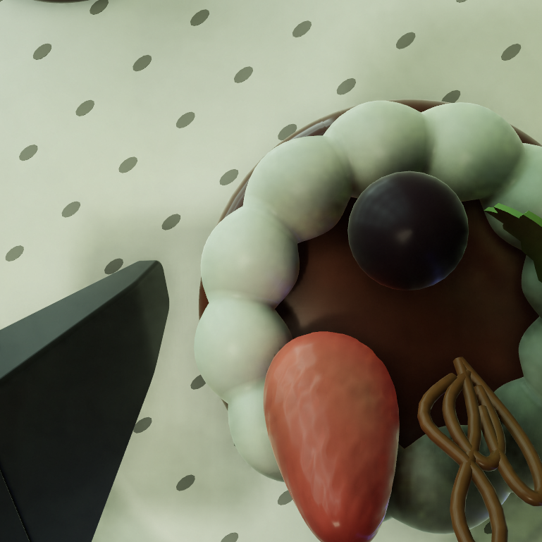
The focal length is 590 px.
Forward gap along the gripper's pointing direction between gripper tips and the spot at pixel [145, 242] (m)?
0.023
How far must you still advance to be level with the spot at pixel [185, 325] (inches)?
0.6
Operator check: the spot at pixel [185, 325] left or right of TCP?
left
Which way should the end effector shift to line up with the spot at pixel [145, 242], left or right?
left
